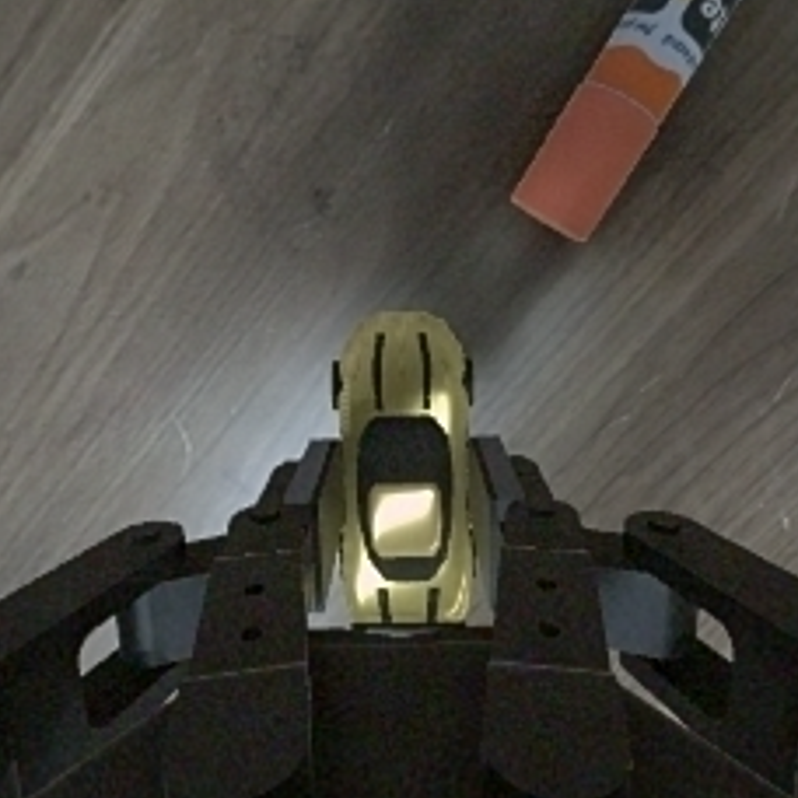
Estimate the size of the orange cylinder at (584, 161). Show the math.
Real size ≈ 3.7 cm
Opposite edges: (547, 223), (624, 98)
Size in pixels = √((624 - 547)² + (223 - 98)²) = 147 px
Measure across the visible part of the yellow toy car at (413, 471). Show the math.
Real size ≈ 2.7 cm
Opposite edges: (343, 473), (464, 471)
Size in pixels = √((464 - 343)² + (473 - 471)²) = 121 px
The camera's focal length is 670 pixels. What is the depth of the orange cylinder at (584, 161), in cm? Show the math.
Depth = focal length · real size / size in pixels = 670 · 3.7 / 147 = 16.9 cm
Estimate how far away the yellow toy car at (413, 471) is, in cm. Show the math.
Depth = focal length · real size / size in pixels = 670 · 2.7 / 121 = 15.0 cm
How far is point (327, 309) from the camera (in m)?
0.21
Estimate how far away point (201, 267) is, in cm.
20.9
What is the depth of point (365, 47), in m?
0.20
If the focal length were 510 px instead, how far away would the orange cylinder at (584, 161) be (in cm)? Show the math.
Depth = focal length · real size / size in pixels = 510 · 3.7 / 147 = 12.8 cm
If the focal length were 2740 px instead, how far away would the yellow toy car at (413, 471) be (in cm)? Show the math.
Depth = focal length · real size / size in pixels = 2740 · 2.7 / 121 = 61.1 cm
